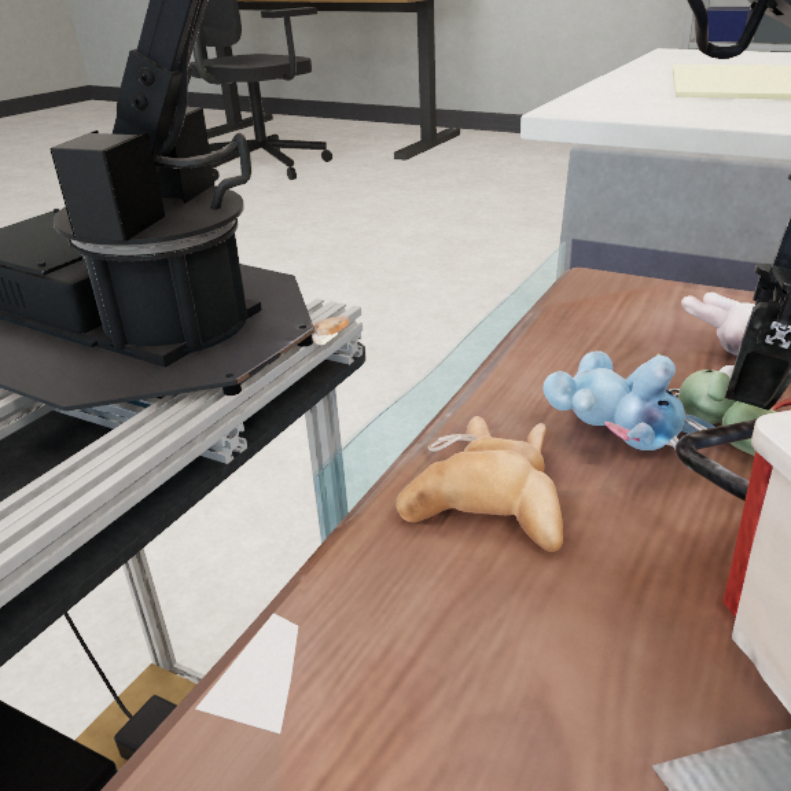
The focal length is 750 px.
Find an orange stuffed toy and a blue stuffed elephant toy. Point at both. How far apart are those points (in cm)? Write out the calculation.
Orange stuffed toy: pixel (500, 466), depth ≈ 34.6 cm
Blue stuffed elephant toy: pixel (659, 422), depth ≈ 38.6 cm
Gap across the image ≈ 8.7 cm
Depth gap = 38.6 - 34.6 = 4.0 cm
Distance = √(gap across the image² + depth gap²) = √(8.7² + 4.0²) = 9.6 cm
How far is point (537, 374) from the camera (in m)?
0.480
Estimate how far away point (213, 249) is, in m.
0.437
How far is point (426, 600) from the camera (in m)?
0.314
